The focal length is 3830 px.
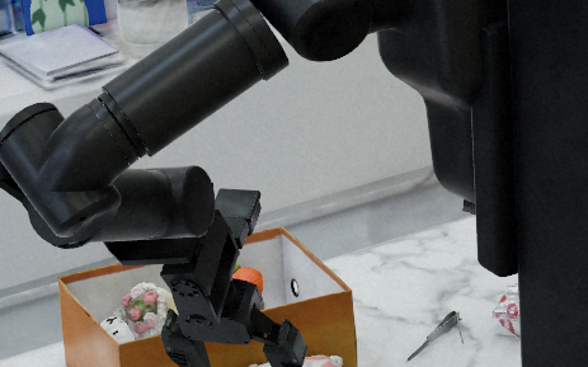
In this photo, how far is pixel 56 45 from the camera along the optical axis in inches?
226.52

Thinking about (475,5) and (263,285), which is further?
(263,285)

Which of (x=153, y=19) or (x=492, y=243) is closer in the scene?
(x=492, y=243)

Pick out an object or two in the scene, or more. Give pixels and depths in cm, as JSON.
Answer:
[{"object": "pale flat square", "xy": [57, 55], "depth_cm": 571.3}]

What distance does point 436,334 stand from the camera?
457.5 centimetres

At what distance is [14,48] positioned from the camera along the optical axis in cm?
574.7

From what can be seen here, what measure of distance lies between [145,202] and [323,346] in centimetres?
57.8

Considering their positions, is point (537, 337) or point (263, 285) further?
point (263, 285)

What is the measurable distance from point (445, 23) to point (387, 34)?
0.11m

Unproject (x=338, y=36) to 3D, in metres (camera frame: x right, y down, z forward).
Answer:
(0.044, -0.145, 3.763)

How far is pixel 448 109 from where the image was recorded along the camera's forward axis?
3.88m

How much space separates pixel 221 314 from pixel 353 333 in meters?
0.35

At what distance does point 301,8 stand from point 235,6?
66 mm

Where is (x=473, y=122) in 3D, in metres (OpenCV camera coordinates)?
(0.179, -0.061, 3.833)

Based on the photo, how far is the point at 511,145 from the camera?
150.22 inches

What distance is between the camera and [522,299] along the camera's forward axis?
12.716 feet

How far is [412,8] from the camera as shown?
380.3cm

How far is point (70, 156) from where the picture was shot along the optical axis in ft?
12.27
